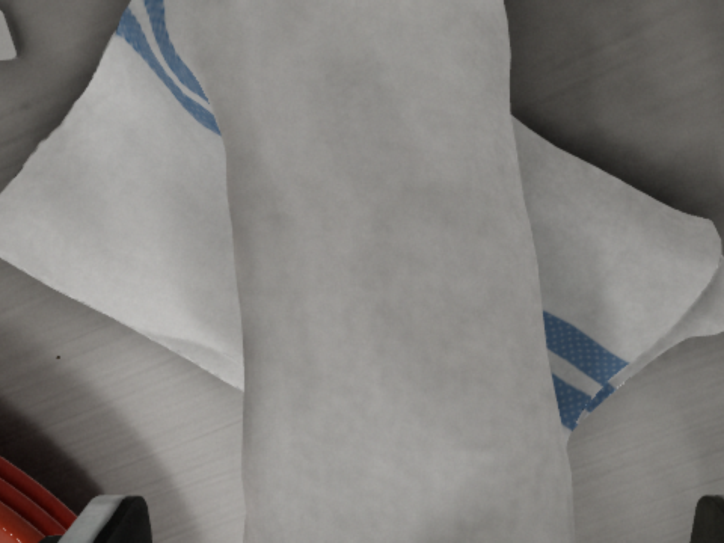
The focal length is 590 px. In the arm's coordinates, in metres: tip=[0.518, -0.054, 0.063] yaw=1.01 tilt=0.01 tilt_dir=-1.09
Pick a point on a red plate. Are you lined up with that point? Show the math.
Red plate: pixel (6, 492)
Going straight down, the gripper lands at: (411, 353)
Error right in the picture: about -0.117 m
Error up in the picture: about -0.044 m
Picture right, in the arm's axes = (cos(yaw), sin(yaw)) = (cos(1.01), sin(1.01)) = (0.532, 0.847)
Picture up, in the arm's axes = (-sin(yaw), cos(yaw)) = (-0.847, 0.532)
Move = error right * picture right + error up * picture up = -0.117 * (0.532, 0.847) + (-0.044) * (-0.847, 0.532) = (-0.025, -0.123) m
New position = tip + move = (0.518, -0.054) + (-0.025, -0.123) = (0.493, -0.177) m
Length of the move = sqrt((-0.025)^2 + (-0.123)^2) = 0.126 m
Lined up (within 0.02 m)? 0.126 >= 0.02, so no
